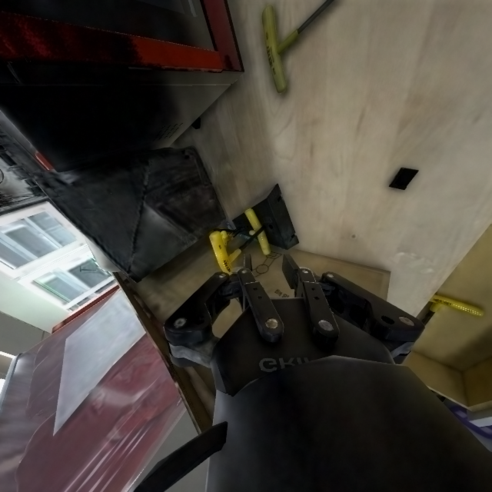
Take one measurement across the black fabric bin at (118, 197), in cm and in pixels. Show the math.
Physical span ≈ 32.5 cm
Edge pixels: (79, 231), (196, 148)
Span in the image = √((196 - 79)² + (231 - 148)²) = 143 px
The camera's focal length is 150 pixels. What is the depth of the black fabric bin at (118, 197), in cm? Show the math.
Distance from the camera = focal length · physical span / span in the image = 150 · 32.5 / 143 = 34.1 cm
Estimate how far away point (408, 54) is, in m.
0.148
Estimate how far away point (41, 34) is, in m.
0.100
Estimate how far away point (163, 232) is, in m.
0.370
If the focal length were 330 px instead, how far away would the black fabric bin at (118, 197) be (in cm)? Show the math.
Distance from the camera = focal length · physical span / span in the image = 330 · 32.5 / 143 = 75.0 cm
